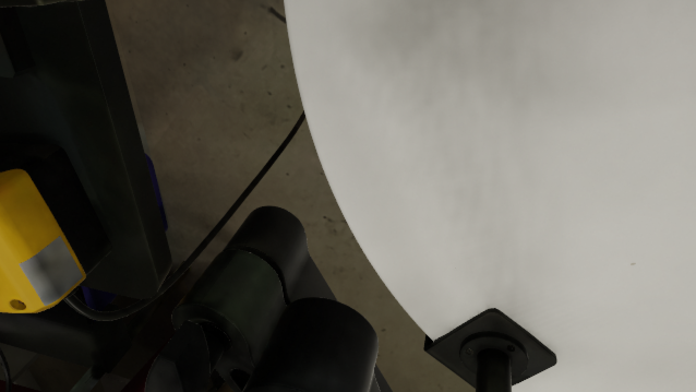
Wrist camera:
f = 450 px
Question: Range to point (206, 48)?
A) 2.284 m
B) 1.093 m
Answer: B)

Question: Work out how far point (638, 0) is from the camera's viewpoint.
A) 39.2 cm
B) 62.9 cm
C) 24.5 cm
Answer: C)

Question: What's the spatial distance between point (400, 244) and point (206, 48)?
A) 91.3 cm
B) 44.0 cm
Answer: A)

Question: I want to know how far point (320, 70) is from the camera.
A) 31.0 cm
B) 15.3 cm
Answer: A)

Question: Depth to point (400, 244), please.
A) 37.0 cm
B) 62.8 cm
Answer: A)

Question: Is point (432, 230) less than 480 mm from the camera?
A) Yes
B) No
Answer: A)

